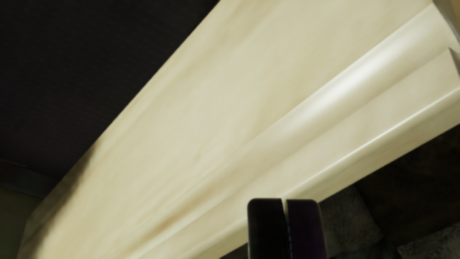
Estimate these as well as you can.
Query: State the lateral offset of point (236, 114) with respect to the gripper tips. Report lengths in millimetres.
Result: For point (236, 114): 7 mm left.
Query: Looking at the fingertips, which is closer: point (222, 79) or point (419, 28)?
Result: It would be point (419, 28).
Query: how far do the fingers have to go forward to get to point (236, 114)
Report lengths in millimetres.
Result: 168 mm ahead.
